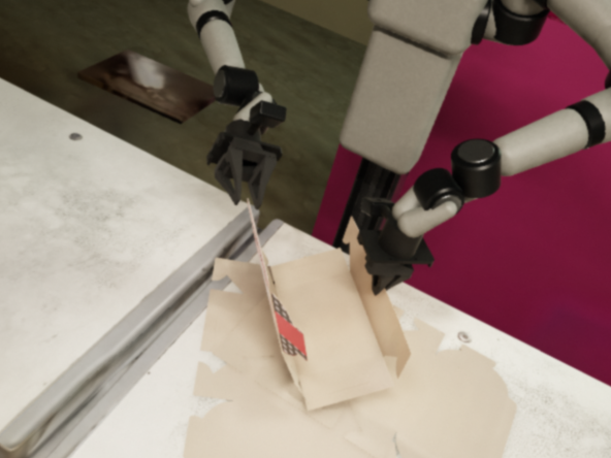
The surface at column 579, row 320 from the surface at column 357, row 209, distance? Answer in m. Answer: 0.93 meters.
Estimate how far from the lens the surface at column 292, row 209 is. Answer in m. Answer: 2.65 meters.
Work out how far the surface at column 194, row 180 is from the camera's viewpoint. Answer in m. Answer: 1.24 meters.
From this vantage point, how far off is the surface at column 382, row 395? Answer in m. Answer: 0.93 meters.
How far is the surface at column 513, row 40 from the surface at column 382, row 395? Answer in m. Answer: 0.64 meters.
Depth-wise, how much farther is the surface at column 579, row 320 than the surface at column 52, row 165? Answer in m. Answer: 0.78 meters.
